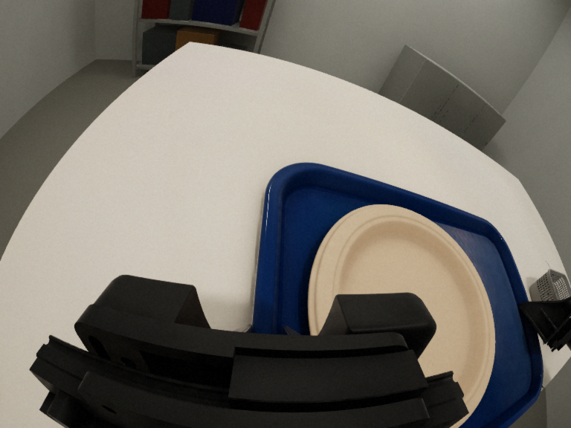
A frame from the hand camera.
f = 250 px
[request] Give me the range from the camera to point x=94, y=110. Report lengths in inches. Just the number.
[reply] 49.6
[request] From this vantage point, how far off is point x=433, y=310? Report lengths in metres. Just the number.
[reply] 0.194
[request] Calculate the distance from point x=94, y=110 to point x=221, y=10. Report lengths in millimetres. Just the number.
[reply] 1140
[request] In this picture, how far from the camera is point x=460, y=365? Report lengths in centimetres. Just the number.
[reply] 16.3
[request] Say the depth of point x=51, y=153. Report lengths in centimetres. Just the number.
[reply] 96.1
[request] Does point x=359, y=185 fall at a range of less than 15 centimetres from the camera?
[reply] no
